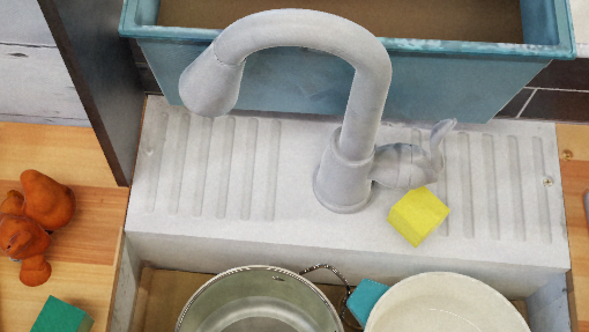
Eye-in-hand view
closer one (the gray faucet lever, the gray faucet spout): The gray faucet spout.
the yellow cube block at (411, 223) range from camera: 20 inches.
